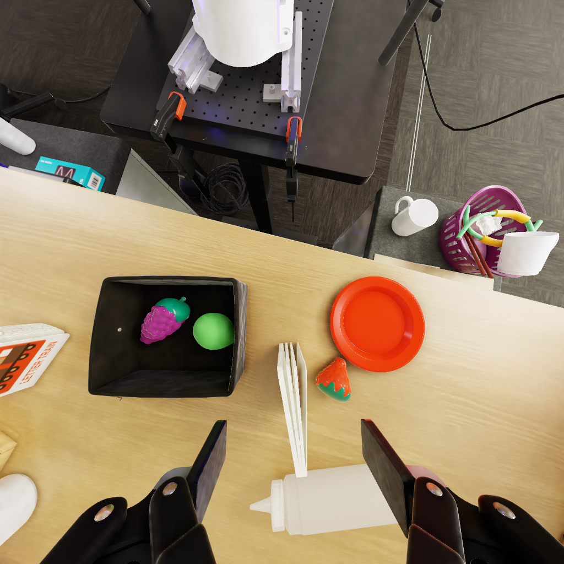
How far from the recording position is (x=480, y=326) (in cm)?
25.6

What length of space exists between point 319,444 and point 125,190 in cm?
88.5

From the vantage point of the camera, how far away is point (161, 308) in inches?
8.48

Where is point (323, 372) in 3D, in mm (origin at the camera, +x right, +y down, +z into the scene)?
(56, 124, 228)

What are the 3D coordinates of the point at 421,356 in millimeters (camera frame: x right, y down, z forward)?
(211, 113, 252)

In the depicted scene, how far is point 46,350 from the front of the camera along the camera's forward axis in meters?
0.240

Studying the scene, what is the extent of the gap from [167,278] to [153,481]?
0.291 metres

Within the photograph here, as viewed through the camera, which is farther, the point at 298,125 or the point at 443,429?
the point at 298,125

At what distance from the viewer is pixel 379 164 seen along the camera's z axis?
3.714 feet

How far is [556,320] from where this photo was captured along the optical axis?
25.6 centimetres

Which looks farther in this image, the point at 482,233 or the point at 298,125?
the point at 482,233

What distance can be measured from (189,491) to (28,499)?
0.410m

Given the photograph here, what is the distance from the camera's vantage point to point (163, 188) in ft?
2.416

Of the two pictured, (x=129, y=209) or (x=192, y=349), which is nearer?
(x=192, y=349)

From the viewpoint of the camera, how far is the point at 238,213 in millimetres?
1100

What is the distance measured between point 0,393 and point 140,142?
1596 millimetres

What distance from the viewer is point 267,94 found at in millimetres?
343
